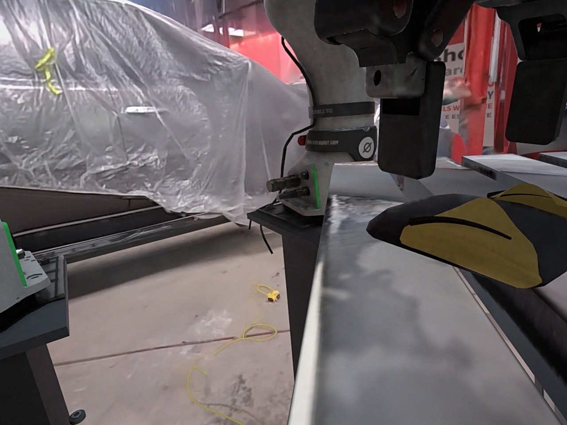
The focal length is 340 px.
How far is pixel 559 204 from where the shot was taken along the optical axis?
0.435ft

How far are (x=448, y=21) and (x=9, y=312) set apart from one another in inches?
18.25

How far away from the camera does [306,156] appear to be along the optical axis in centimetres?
61.2

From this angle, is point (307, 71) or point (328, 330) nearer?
point (328, 330)

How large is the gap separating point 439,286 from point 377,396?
0.182 ft

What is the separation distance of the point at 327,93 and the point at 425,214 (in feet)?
1.434

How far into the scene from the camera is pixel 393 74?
10.4 cm

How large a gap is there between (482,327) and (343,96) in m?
0.488

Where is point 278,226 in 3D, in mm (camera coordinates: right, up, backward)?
(-8, -25, -619)

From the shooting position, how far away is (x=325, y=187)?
57.3 centimetres

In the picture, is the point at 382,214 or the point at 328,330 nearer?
the point at 328,330

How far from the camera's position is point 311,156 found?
0.598 m

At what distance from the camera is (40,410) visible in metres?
0.408

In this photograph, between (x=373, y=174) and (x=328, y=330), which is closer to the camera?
(x=328, y=330)

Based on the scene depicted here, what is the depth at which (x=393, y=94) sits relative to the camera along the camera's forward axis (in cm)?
10.6

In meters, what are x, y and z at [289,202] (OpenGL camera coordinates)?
(0.011, 0.018, -0.648)

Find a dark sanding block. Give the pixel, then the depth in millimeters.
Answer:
[505,247], 108 millimeters

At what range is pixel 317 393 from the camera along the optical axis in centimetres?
7.7
